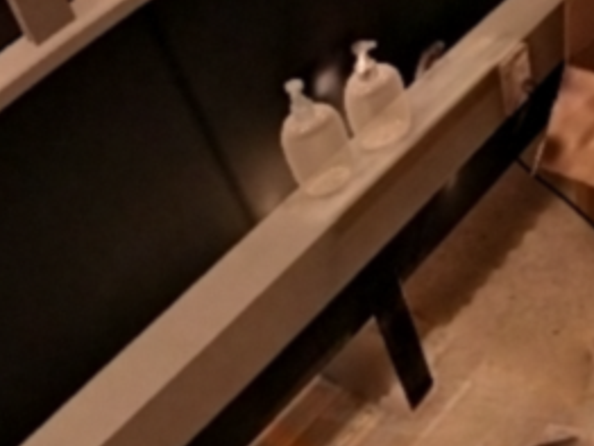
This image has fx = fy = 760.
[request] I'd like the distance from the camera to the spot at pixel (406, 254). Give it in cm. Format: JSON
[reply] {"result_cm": 128.5}
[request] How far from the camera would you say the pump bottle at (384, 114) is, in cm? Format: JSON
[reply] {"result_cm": 98.9}
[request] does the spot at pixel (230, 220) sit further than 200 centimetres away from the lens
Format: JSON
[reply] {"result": false}
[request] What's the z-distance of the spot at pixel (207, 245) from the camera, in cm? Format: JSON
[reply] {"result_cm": 96.3}
